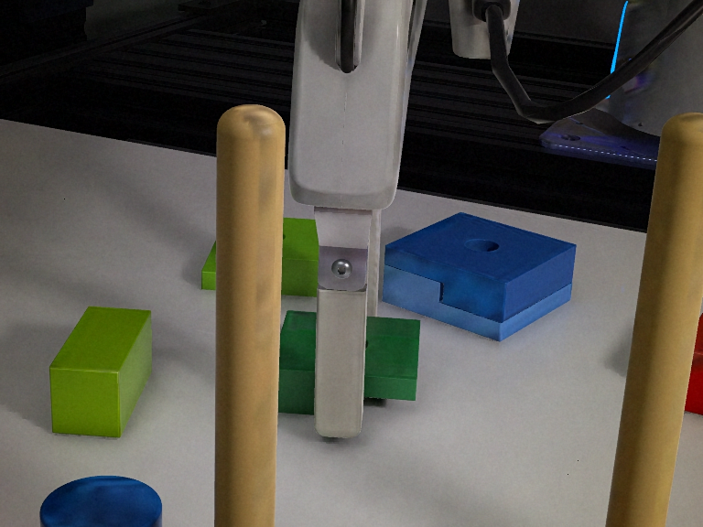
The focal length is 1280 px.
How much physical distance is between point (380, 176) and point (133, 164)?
44.4 cm

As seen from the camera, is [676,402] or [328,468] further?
[328,468]

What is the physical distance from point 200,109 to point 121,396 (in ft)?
1.806

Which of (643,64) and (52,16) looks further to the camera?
(52,16)

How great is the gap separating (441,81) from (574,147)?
0.221 metres

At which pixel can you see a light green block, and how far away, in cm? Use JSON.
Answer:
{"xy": [87, 375], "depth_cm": 49.0}

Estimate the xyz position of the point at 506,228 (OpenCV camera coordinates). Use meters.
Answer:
(0.080, -0.018, 0.655)

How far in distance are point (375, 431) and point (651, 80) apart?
47.7cm

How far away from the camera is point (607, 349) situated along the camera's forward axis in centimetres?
59.8

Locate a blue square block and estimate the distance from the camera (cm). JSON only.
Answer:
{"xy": [499, 272], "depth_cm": 59.9}

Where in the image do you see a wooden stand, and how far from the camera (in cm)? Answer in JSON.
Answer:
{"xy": [245, 231], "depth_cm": 25.4}

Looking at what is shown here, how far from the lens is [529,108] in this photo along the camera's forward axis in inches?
14.55

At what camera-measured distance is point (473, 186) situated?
0.947 meters

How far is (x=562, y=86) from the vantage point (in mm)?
1111

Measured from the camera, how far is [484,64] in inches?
51.96

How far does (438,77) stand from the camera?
1116 mm

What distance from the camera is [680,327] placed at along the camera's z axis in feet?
0.900

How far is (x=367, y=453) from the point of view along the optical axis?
49.9cm

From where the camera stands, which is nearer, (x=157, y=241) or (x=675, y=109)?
(x=157, y=241)

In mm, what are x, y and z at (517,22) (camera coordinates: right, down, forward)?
(202, -293, 1550)
